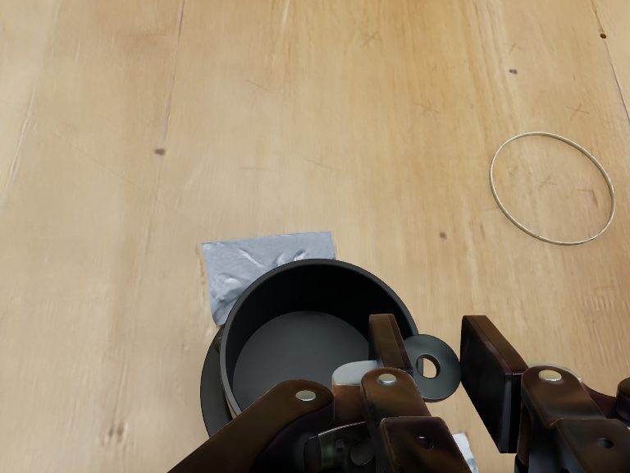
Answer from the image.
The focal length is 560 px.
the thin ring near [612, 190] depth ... 0.345 m.
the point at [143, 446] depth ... 0.252 m.
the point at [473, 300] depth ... 0.304 m.
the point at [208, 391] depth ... 0.262 m.
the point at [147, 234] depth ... 0.298 m.
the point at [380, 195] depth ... 0.326 m.
